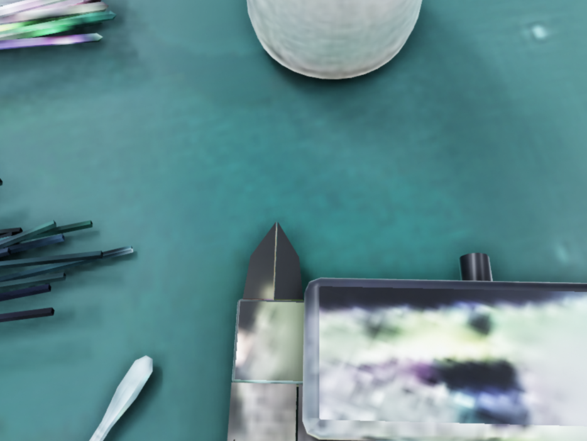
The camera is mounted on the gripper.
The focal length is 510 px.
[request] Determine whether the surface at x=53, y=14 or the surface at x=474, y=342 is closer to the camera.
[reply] The surface at x=474, y=342
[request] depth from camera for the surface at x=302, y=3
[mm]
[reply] 110 mm
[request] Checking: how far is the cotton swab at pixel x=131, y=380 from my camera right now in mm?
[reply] 104 mm
